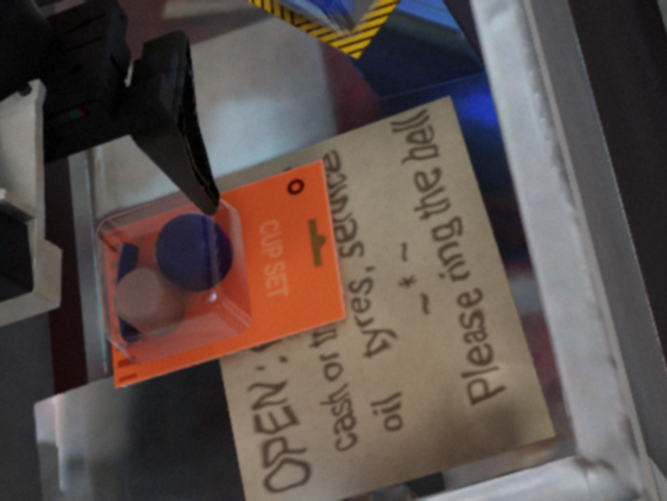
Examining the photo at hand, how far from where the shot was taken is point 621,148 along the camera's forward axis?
108.7 centimetres

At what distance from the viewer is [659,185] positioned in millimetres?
1259

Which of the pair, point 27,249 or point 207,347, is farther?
point 207,347

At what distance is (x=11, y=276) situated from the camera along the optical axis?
2.093 feet

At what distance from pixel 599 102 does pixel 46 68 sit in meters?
0.450

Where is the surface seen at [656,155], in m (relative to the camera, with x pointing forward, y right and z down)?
(1.323, 0.248, -0.073)

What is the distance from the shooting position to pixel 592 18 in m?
1.181

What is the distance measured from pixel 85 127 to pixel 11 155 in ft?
0.108

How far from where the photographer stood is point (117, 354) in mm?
825

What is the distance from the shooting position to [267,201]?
0.828 metres

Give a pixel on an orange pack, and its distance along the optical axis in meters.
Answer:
(260, 284), 0.810 meters

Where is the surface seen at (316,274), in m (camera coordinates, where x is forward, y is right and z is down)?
(0.800, -0.008, 0.011)

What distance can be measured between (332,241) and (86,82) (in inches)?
6.68

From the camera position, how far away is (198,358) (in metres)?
0.806

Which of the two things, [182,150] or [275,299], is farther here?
[275,299]

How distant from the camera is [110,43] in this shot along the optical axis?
699mm

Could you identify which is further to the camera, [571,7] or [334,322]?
[571,7]

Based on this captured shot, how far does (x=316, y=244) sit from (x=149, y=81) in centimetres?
14.6
